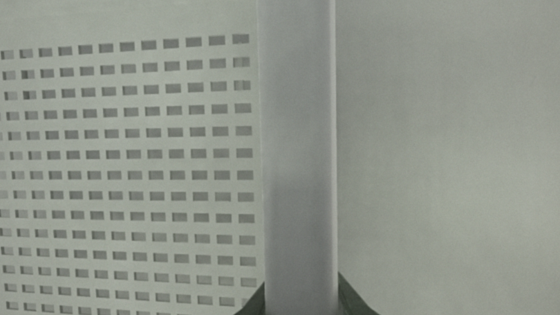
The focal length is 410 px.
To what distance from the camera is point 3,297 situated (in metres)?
0.255

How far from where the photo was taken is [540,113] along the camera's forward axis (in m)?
0.259

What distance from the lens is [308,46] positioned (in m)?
0.093

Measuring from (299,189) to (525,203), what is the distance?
0.776 ft

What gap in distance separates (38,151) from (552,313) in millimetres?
416

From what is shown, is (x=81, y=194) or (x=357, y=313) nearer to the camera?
(x=357, y=313)

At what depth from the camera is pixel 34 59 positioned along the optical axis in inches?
9.48

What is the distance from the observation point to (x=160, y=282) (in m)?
0.226

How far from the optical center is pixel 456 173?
0.275 metres

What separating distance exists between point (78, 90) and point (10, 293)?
132 mm

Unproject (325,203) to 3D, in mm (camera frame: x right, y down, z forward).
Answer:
(11, 11, 95)

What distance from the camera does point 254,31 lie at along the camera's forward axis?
0.676ft

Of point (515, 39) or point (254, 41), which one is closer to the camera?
point (254, 41)

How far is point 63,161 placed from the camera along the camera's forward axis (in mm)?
239

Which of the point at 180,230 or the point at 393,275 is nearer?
the point at 180,230

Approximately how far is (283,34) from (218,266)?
0.502 ft

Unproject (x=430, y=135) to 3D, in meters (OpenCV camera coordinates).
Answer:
(0.105, -0.015, 0.278)
